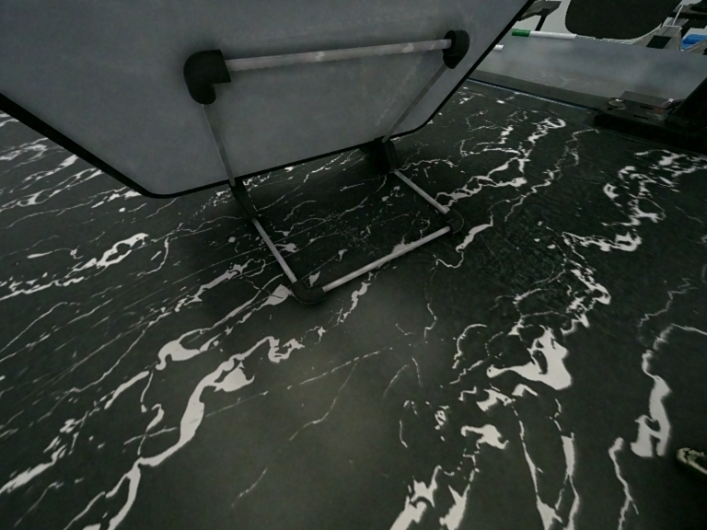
The camera's distance to the spot at pixel (x=171, y=234) comes out to 22.0 cm.
Between the marker at (x=571, y=37) and the stand at (x=202, y=71), the one lying at greater depth is the marker.
The image puts the spot at pixel (x=524, y=318) at a depth of 16.3 cm.
In this image, the depth of the spot at pixel (x=109, y=6) is roughly 8.1 cm.
The Euclidean distance from the marker at (x=571, y=37) to the stand at (x=202, y=71) measures 89.0 cm.
The spot at pixel (x=587, y=350) appears at a camera distance of 15.0 cm.
Going straight from the spot at pixel (x=524, y=318) to the spot at pixel (x=109, y=6) covers 25.6 cm.
